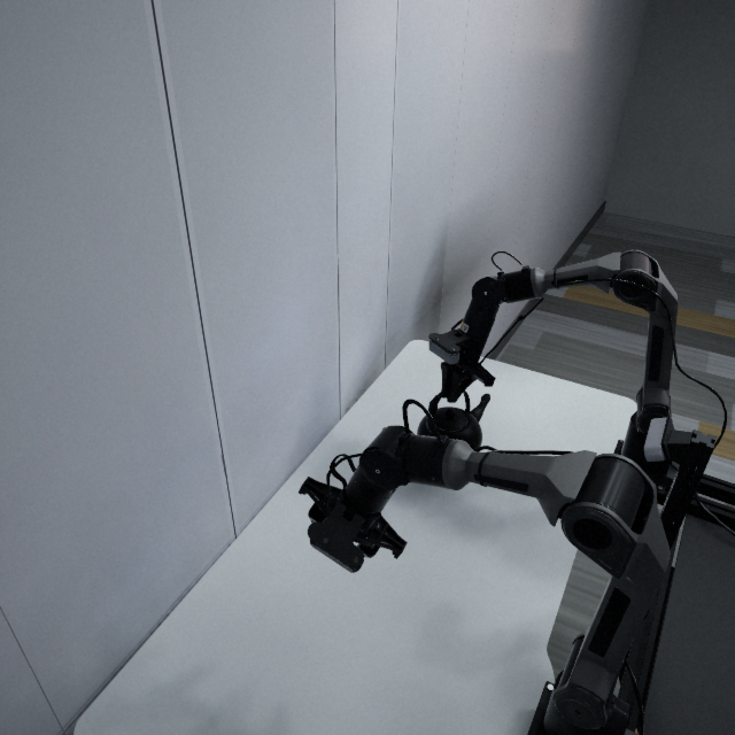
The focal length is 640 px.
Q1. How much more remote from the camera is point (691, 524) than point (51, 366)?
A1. 0.51 m

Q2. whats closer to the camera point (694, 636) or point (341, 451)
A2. Point (694, 636)

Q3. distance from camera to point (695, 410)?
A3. 2.75 m

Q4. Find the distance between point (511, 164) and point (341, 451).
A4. 1.50 m

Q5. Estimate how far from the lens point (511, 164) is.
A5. 2.40 m

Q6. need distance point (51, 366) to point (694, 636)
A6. 1.03 m

